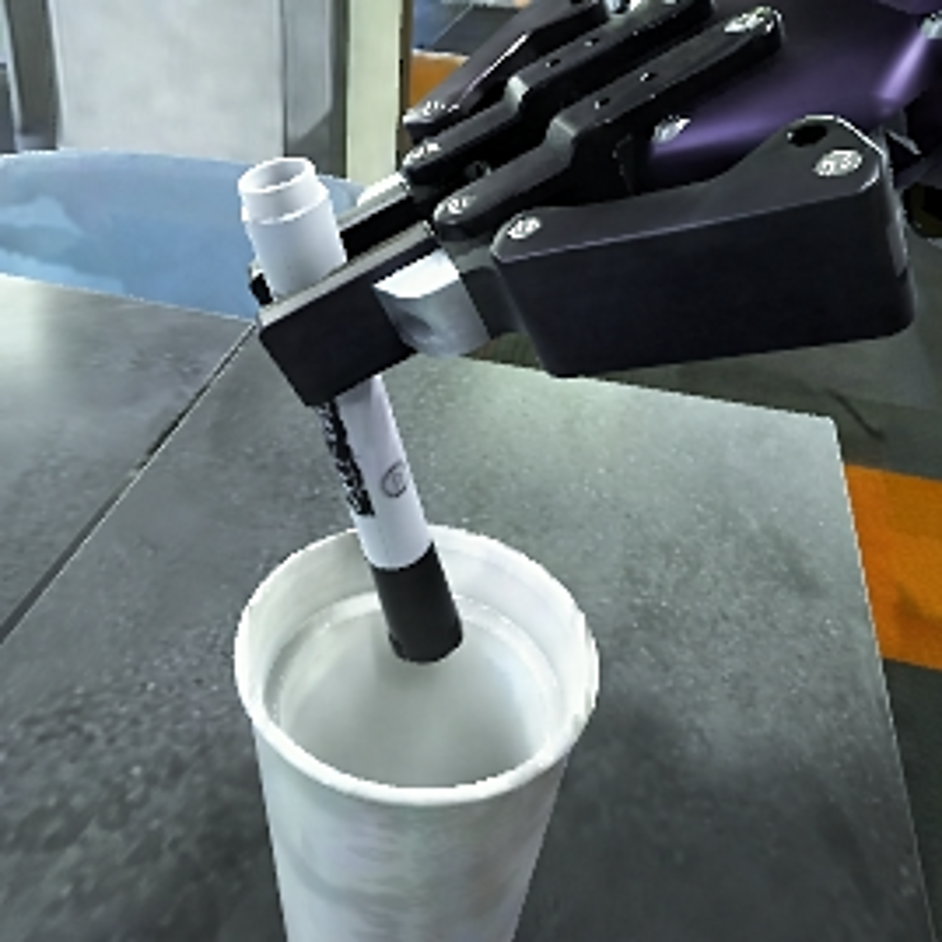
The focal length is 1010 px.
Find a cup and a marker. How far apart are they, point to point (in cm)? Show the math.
Cup: pixel (351, 793), depth: about 21.8 cm
Marker: pixel (390, 502), depth: about 21.8 cm
Gap in the image plane: about 6.3 cm
Depth gap = 21.8 - 21.8 = 0.0 cm
Straight-line distance = sqrt(gap in the image plane^2 + depth gap^2) = sqrt(6.3^2 + 0.0^2) = 6.3 cm
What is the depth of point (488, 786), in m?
0.219
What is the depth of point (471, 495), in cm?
54.1
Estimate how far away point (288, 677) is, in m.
0.276
